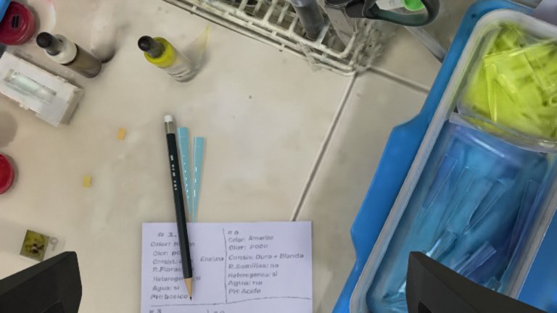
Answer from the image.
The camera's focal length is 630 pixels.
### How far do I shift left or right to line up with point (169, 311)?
Left by 7.7 centimetres

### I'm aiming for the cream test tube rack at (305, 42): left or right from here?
Right

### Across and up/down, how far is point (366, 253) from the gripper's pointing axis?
Right by 7.3 centimetres, down by 15.3 centimetres

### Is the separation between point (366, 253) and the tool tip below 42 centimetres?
Yes

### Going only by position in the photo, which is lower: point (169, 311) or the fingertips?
Point (169, 311)

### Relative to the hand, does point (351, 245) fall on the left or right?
Right

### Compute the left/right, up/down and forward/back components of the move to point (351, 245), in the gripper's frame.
Right by 6.5 centimetres, down by 16.5 centimetres, forward by 26.4 centimetres

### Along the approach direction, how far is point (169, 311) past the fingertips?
25.4 centimetres

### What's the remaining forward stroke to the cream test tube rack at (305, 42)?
27.6 centimetres

